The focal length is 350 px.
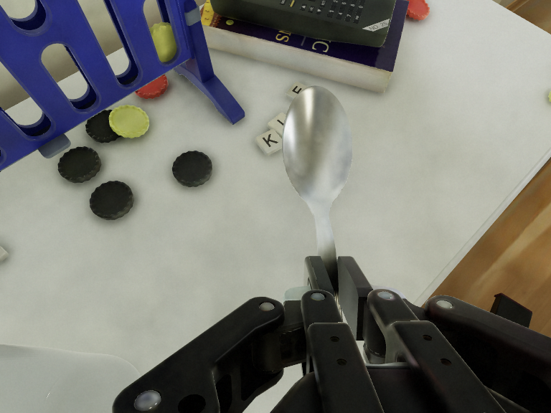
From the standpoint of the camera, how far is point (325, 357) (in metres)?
0.09

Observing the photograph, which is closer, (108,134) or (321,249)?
(321,249)

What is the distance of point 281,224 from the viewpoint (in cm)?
27.3

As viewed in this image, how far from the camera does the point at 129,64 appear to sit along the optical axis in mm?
260

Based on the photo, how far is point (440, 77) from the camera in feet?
1.13

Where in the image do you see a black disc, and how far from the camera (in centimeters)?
(79, 171), 28.1 centimeters

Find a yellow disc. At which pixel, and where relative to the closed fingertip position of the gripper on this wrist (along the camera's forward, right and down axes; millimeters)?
[122, 119], offset (129, -156, -108)

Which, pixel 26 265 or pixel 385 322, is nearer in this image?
pixel 385 322

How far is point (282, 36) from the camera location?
321 millimetres

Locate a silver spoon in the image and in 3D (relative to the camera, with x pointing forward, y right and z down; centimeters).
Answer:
[326, 158], at (20.2, 3.0, -2.8)

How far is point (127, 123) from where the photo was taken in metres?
0.30

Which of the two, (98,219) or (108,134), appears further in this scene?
(108,134)

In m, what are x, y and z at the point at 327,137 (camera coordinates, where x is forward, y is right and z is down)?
(0.203, 0.030, -0.040)

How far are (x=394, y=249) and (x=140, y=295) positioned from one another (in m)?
0.19

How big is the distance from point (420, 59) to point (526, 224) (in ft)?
2.78

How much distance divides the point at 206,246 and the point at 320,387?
0.20 metres

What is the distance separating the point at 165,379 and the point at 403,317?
72 mm

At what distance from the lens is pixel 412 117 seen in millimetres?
323

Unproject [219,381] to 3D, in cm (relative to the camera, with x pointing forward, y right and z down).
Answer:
(10.1, -1.6, 5.1)

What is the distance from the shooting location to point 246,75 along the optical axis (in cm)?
33.8
